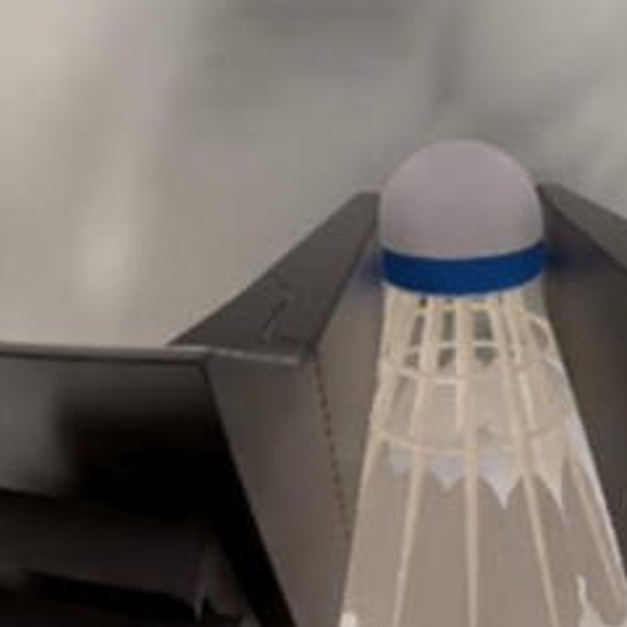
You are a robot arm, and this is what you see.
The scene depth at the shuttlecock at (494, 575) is 8.9 centimetres.
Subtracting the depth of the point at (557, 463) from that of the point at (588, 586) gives -4.1 centimetres.
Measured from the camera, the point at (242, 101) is 11.7 centimetres away.
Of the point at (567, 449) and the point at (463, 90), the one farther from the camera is the point at (463, 90).
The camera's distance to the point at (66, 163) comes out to 12.4 centimetres.
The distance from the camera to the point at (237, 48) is 11.2 centimetres.
